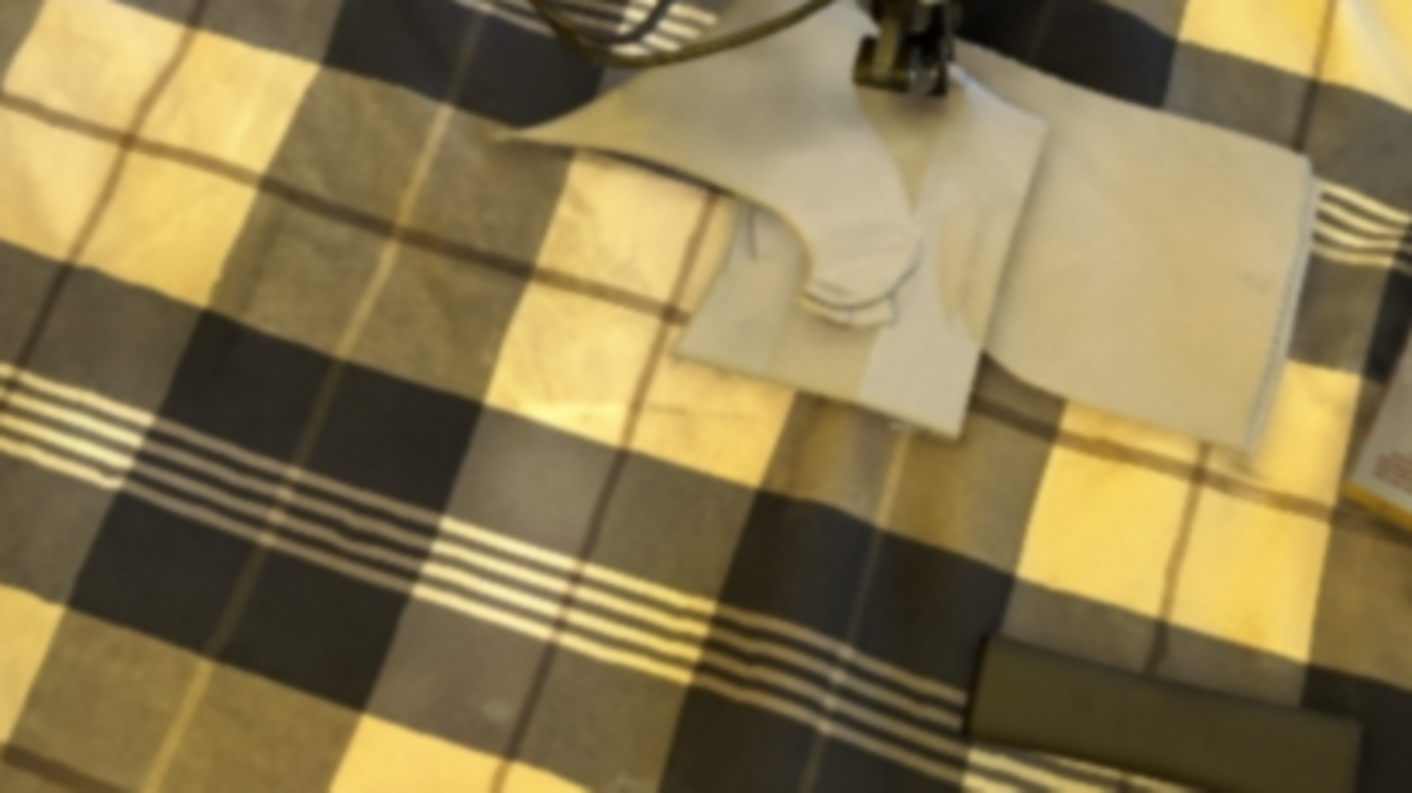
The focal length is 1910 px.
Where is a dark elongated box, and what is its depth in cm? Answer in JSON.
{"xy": [1231, 753], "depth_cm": 90.6}
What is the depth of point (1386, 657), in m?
0.94
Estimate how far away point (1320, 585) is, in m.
0.95
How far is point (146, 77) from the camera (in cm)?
105.8
